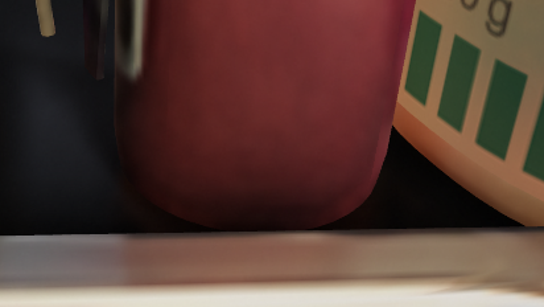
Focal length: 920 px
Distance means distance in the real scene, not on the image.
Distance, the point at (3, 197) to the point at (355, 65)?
0.077 m.

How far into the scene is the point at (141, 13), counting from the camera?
0.160 m.

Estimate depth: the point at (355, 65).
0.160 m.

